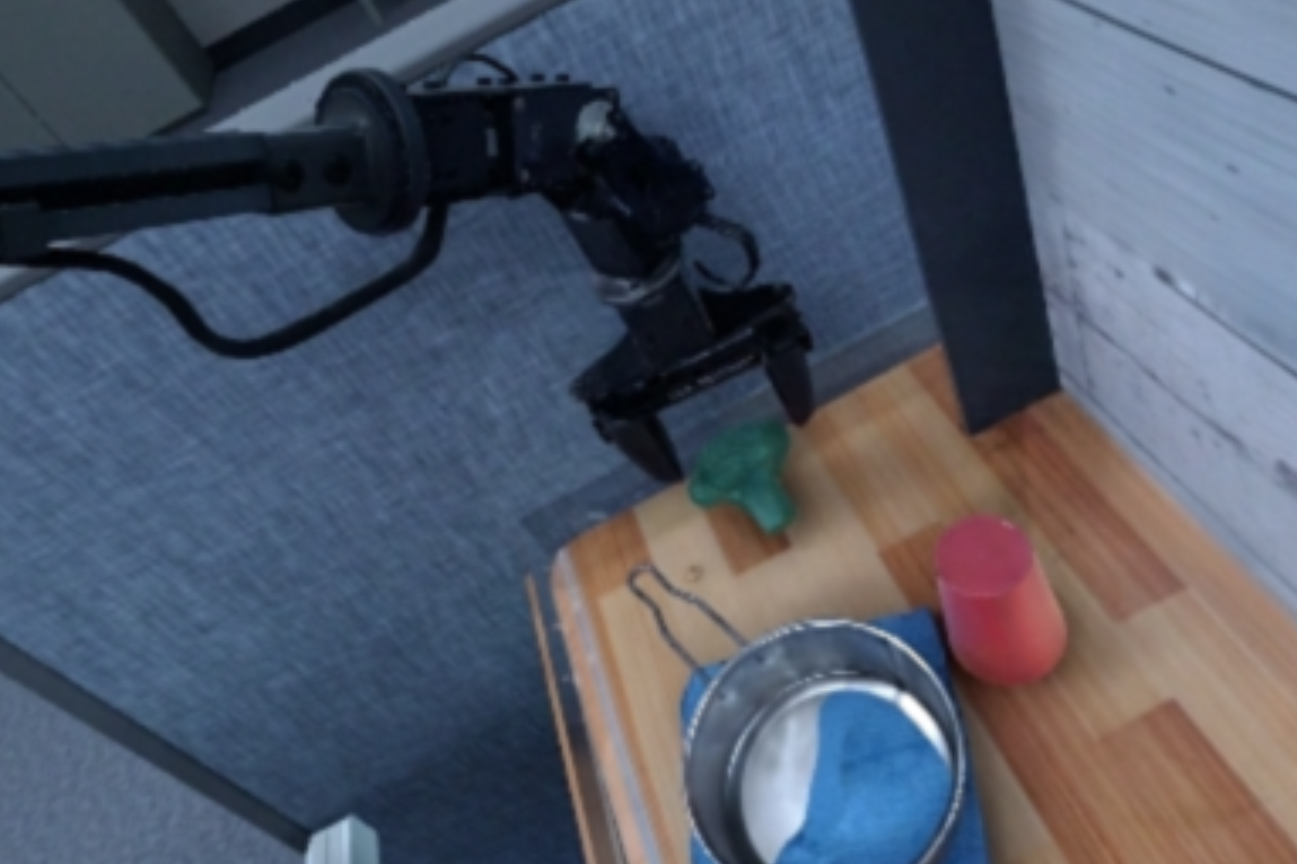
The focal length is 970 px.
What's the minimum gripper opening that fits around the cup seen at (997, 628), in centimetres?
=> 3.8 centimetres
From the camera, how far is the green broccoli, in centimetres?
=> 42.4 centimetres
Could you estimate how far the silver metal pan seen at (773, 730) is from the camera, in centimetres?
=> 36.5 centimetres
